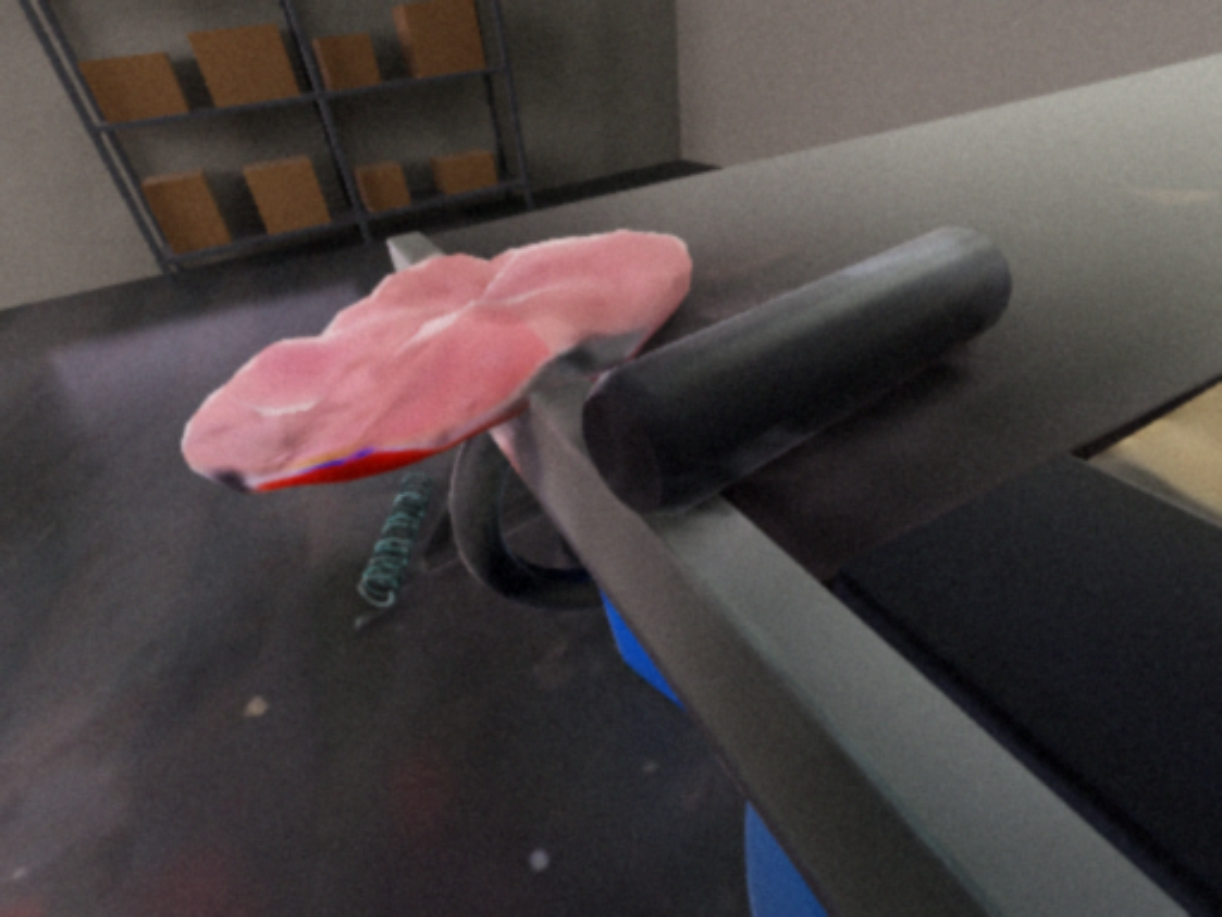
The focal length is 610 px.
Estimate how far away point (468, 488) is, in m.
0.883
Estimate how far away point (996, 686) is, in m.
0.099
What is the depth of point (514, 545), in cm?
134.5
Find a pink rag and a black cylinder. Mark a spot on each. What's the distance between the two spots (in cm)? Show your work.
Pink rag: pixel (344, 421), depth ~ 18.4 cm
Black cylinder: pixel (681, 395), depth ~ 12.7 cm
Gap across the image ~ 9.4 cm
Depth gap = 18.4 - 12.7 = 5.7 cm
Distance = sqrt(gap across the image**2 + depth gap**2) = sqrt(9.4**2 + 5.7**2) = 11.0 cm
